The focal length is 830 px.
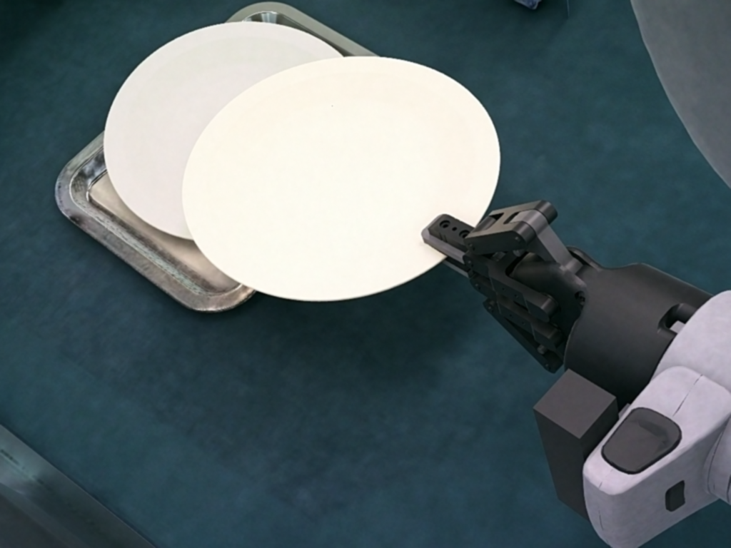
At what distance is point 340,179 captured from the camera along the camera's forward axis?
0.552m

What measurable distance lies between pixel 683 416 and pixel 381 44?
1.466 feet

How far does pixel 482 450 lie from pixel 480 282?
0.118m

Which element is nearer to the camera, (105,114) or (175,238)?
(175,238)

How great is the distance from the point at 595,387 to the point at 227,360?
287mm

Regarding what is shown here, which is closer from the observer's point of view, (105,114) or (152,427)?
(152,427)

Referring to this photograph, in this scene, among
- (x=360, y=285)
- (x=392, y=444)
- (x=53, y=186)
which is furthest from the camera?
(x=53, y=186)

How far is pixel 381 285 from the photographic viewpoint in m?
0.487

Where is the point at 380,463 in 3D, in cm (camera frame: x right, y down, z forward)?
(1.0, 12.1, 52.7)

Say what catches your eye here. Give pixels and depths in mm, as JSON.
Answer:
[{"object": "white plate", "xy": [324, 149], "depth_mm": 569}, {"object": "silver metal tray", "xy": [115, 240], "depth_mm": 605}]

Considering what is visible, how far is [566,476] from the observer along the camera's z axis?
0.389 metres

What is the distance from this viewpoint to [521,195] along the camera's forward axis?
2.020ft

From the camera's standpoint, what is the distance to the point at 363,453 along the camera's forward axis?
531 mm

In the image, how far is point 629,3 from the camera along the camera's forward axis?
0.699 m

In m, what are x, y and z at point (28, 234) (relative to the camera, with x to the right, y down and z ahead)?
(-0.256, -0.030, 0.629)

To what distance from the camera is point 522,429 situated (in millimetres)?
532

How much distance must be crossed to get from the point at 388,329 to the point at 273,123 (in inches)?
6.56

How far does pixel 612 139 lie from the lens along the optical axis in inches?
24.96
